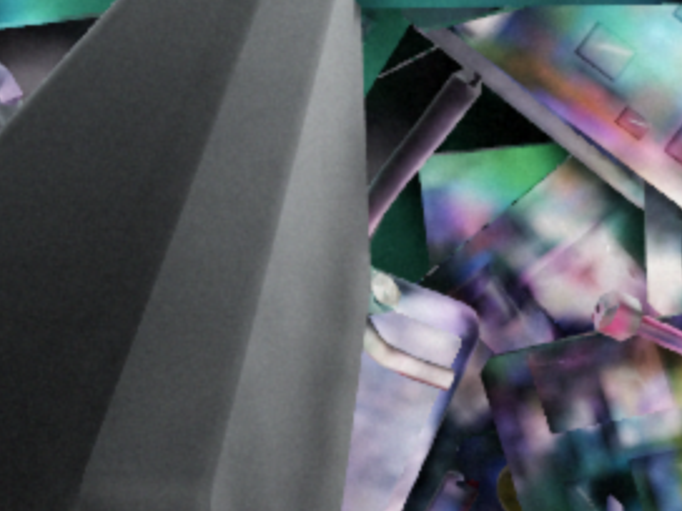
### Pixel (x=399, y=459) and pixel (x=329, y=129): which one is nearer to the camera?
Pixel (x=329, y=129), it seems.

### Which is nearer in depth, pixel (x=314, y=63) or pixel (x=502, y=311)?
Pretty sure it's pixel (x=314, y=63).

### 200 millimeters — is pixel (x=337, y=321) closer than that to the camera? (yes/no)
Yes.

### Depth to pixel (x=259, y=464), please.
Pixel (x=259, y=464) sits about 62 millimeters away.

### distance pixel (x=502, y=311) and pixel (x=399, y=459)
Close to 13 millimeters.

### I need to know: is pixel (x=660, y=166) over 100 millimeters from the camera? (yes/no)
Yes.

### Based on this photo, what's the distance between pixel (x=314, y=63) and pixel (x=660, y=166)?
It's about 73 millimeters.

